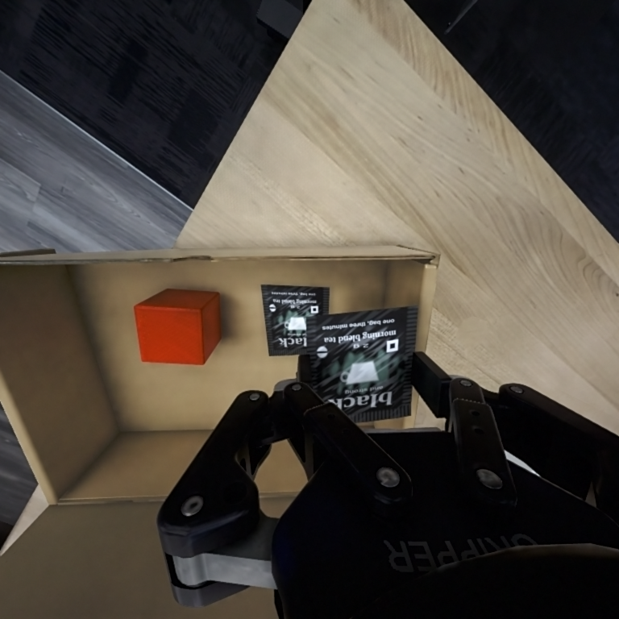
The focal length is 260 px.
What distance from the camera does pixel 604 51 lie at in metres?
0.890

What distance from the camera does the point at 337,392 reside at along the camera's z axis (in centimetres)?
16.1

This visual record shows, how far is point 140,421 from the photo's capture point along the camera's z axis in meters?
0.297

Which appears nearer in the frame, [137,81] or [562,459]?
[562,459]

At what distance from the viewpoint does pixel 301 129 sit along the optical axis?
208 millimetres

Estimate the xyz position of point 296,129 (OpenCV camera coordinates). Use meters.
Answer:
(-0.011, -0.146, 0.208)

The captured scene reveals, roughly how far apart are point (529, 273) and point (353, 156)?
20.5 cm

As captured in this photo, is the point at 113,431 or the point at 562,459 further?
the point at 113,431

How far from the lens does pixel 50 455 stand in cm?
22.1

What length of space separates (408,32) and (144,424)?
1.460 ft

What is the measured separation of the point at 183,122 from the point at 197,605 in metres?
1.237

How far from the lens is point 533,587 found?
0.029m

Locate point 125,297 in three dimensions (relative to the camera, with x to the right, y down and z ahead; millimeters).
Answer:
(-179, -11, 248)

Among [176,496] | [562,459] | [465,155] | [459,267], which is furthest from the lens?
[459,267]

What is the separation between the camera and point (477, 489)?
62 millimetres

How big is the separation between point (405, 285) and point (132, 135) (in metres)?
1.219

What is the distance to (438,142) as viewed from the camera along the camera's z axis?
212mm
